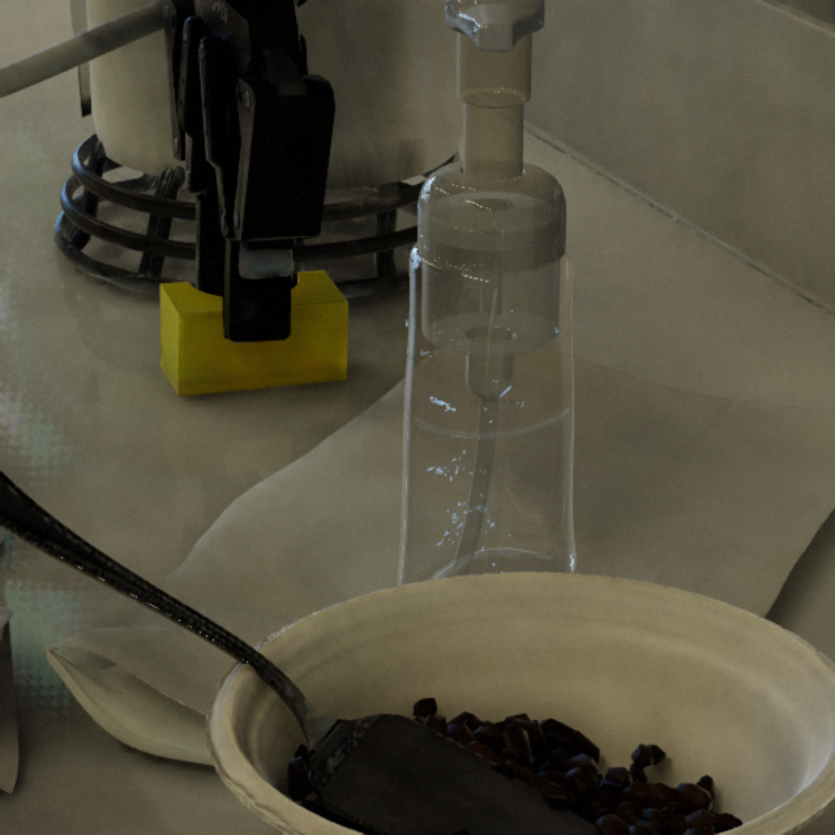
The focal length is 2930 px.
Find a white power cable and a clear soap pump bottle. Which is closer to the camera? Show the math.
White power cable: at (112, 34), depth: about 105.7 cm
Clear soap pump bottle: at (469, 364), depth: about 83.3 cm
Depths: 83.3 < 105.7
Answer: clear soap pump bottle
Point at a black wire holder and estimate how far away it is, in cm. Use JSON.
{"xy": [88, 225], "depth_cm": 114.2}
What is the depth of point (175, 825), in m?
0.76
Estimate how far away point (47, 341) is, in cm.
108.1
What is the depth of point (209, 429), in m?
1.01
